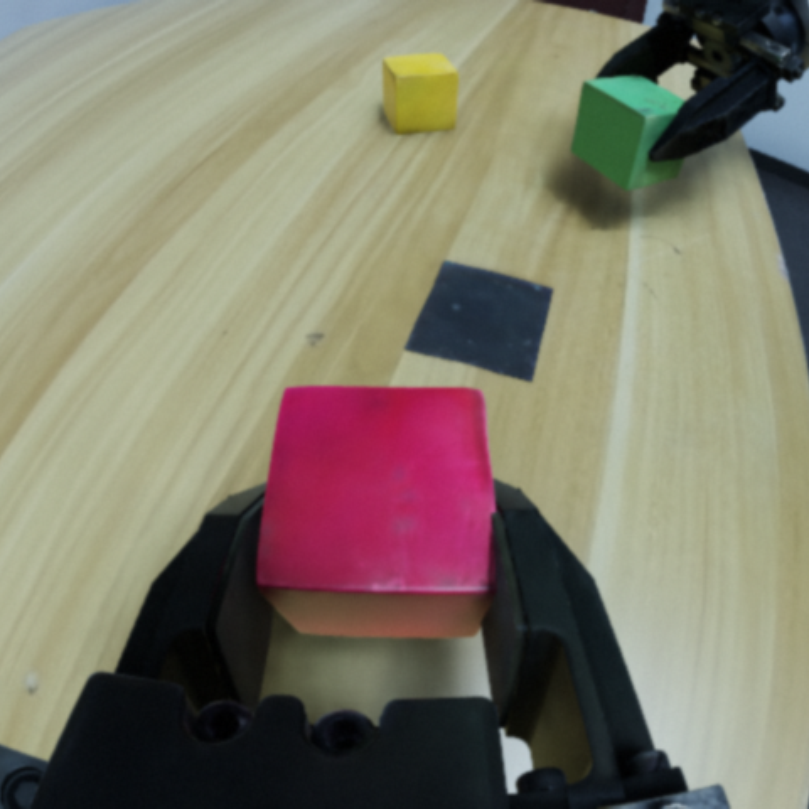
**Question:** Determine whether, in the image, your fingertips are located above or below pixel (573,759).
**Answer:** Above.

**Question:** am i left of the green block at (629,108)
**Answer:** Yes.

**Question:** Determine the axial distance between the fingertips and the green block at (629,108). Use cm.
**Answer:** 13.0 cm.

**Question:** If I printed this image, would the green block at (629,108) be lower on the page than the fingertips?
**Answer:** No.

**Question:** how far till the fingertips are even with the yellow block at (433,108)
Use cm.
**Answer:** 24.0 cm.

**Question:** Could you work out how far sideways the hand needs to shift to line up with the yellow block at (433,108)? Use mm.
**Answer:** Right 16 mm.

